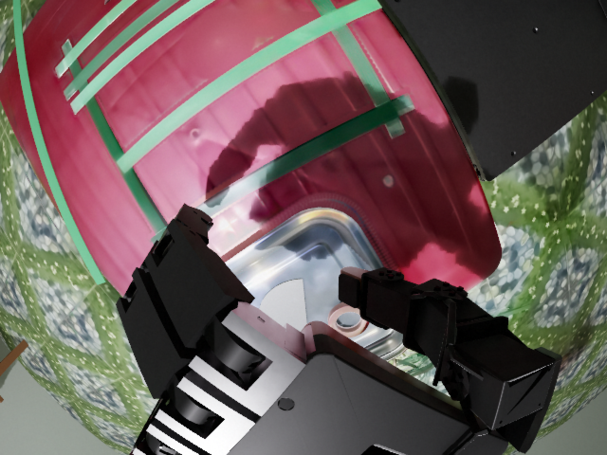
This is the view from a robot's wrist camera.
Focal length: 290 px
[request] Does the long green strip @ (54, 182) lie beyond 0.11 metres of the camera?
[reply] Yes.
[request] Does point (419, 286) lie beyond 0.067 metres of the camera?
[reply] Yes.
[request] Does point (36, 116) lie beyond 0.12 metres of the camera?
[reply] Yes.
